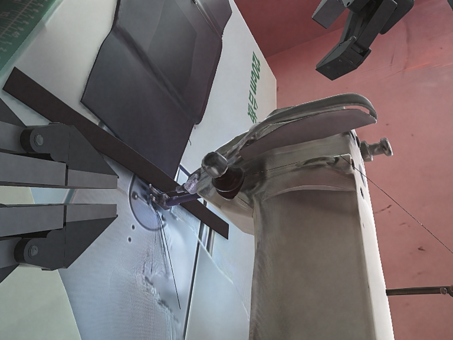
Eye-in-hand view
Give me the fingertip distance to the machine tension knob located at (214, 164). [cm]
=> 10.7
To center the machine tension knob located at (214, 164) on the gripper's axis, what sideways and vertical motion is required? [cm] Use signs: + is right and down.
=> (3.8, -2.4)
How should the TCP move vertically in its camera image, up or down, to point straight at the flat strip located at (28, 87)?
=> up
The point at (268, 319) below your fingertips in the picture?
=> yes
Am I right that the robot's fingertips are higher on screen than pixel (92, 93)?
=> no
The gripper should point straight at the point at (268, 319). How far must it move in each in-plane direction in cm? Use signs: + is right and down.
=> (8.0, 7.1)
